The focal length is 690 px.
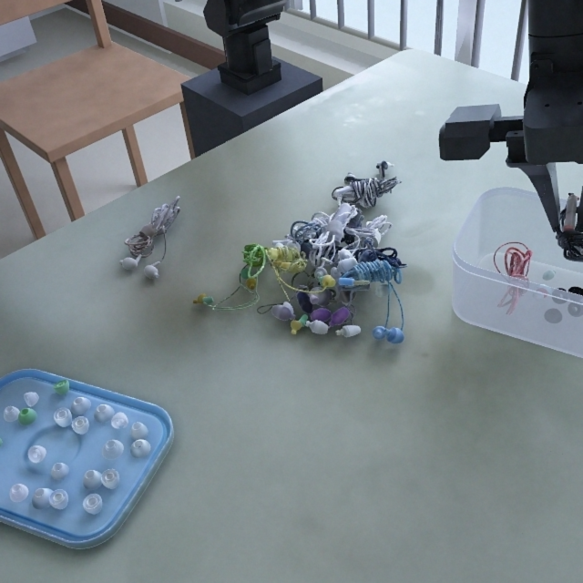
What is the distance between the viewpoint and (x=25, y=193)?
75.19 inches

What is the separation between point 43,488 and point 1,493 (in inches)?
1.34

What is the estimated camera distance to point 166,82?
168.8 centimetres

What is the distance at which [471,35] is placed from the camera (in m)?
1.88

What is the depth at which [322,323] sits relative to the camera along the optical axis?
0.58m

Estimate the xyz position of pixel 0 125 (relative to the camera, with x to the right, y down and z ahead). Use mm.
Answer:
(-687, -392, 1631)

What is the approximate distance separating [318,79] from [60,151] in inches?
30.84

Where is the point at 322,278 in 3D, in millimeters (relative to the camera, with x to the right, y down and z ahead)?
(27, -11, 595)

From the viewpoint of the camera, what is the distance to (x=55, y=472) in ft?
1.62

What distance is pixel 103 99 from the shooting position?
164.6 cm

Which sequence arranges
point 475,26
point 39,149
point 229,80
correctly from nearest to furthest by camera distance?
point 229,80 < point 39,149 < point 475,26

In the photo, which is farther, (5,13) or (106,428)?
(5,13)

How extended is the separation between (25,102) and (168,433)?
4.549ft

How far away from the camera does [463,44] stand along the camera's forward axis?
1918 mm

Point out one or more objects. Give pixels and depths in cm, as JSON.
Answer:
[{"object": "green earphones", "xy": [259, 253], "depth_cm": 64.0}, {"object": "yellow earphones", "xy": [281, 254], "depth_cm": 61.3}, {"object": "white earphones", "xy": [163, 224], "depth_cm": 69.9}, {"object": "wooden chair", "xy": [46, 114], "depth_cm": 161.3}]

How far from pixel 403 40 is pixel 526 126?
5.574ft

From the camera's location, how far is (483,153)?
20.55 inches

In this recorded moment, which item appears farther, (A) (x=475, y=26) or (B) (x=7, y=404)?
(A) (x=475, y=26)
